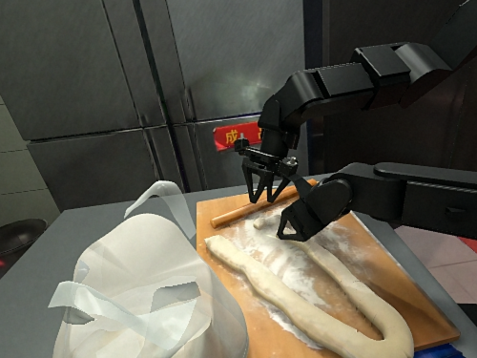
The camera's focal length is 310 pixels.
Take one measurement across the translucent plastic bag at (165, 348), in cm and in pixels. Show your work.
True span ≈ 19.6 cm
Endpoints: (55, 343), (247, 352)
Span in pixels = √((247 − 55)² + (352 − 343)²) = 192 px
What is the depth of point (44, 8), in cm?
106.8
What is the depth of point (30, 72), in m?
1.16
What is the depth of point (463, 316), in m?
0.44
